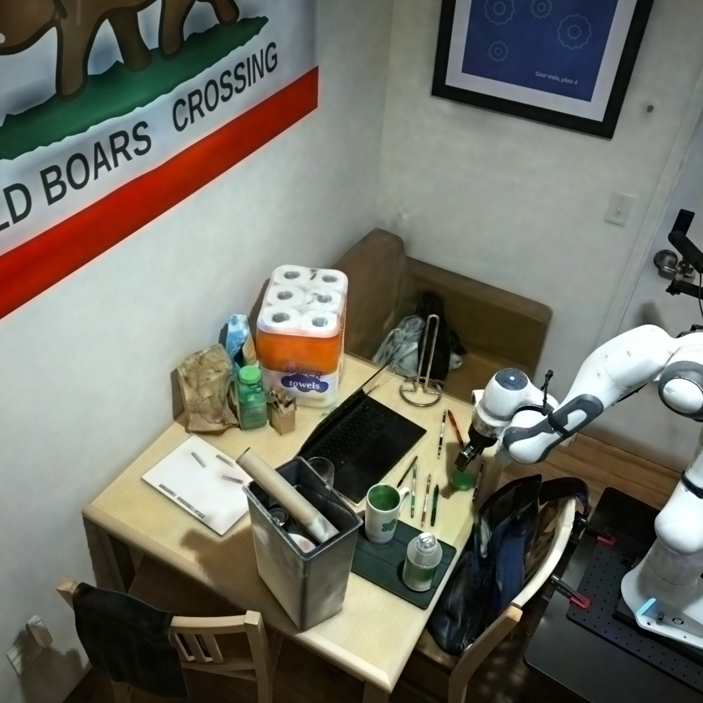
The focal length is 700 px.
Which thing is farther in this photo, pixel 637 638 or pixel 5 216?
pixel 637 638

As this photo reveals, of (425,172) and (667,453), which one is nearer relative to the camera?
(425,172)

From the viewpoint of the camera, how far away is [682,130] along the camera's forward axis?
2.12m

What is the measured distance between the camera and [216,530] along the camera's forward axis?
1778 mm

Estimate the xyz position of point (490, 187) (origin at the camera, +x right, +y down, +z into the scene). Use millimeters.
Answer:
(509, -600, 2561)

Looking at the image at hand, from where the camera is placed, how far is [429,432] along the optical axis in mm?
2086

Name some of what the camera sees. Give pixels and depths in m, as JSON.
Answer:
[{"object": "grey bin", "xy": [313, 602], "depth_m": 1.520}, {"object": "cardboard tube", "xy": [247, 464], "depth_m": 1.430}, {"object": "flat white slab", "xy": [207, 496], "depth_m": 1.853}, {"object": "metal stand", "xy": [412, 390], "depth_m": 2.204}, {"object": "black garment", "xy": [121, 626], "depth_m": 1.528}]

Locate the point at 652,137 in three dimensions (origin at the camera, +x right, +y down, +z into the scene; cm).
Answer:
(94.3, -67.1, 218.6)

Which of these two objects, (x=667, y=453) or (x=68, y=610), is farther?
(x=667, y=453)

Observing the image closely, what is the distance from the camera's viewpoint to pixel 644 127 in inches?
85.89

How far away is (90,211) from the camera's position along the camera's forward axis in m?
1.46

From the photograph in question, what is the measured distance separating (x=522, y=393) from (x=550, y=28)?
49.35 inches

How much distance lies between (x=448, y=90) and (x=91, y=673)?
2229 millimetres

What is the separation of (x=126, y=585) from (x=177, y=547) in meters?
0.44

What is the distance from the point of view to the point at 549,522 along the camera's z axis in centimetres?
196.3

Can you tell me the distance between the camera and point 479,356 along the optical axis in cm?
281.6

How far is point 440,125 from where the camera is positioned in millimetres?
2517

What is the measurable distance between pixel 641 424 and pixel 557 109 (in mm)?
1403
